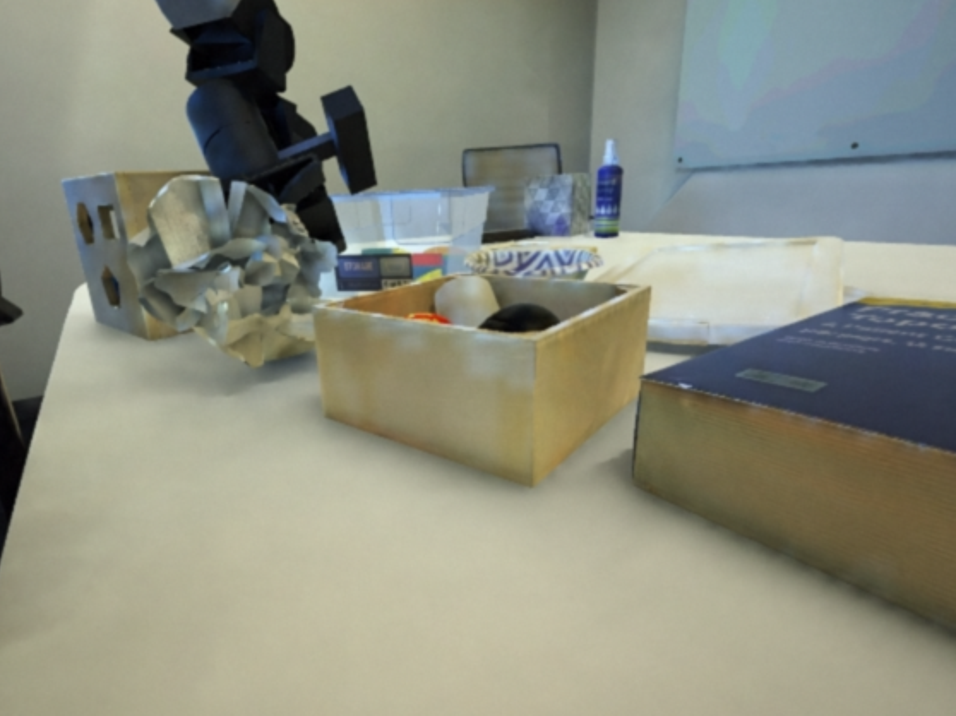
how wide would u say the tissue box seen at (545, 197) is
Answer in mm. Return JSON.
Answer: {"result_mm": 150}
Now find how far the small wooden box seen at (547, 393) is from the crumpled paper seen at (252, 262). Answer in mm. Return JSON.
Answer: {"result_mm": 212}
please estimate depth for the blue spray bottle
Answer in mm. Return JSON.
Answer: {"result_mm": 1106}
